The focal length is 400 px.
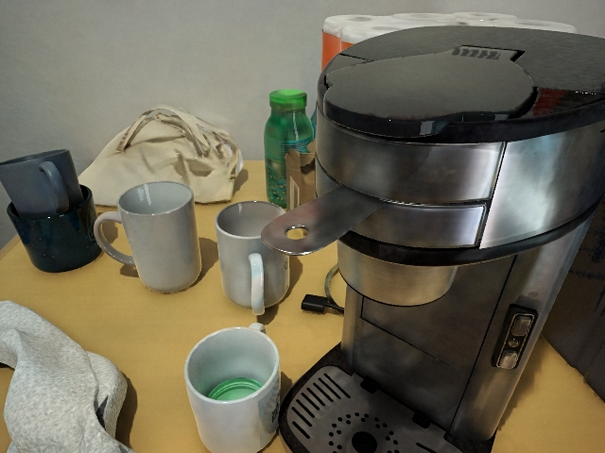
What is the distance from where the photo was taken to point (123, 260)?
527 millimetres

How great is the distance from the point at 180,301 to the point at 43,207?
0.696ft

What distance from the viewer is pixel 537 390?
1.345ft

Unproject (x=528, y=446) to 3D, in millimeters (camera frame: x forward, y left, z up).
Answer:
(361, -202, -197)

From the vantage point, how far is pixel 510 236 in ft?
0.589

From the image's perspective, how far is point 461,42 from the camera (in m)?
0.255

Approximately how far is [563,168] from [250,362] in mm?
308

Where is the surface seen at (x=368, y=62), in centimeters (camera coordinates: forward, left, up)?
(21.7, -3.5, 8.8)

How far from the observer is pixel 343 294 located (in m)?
0.528

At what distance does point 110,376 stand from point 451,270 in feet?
1.042

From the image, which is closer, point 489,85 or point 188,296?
point 489,85

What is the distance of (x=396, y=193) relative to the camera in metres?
0.165

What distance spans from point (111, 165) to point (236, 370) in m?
0.488

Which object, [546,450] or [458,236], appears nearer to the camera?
[458,236]

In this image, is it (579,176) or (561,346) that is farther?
(561,346)

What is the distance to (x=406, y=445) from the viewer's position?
13.44 inches

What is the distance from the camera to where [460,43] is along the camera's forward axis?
0.831 ft
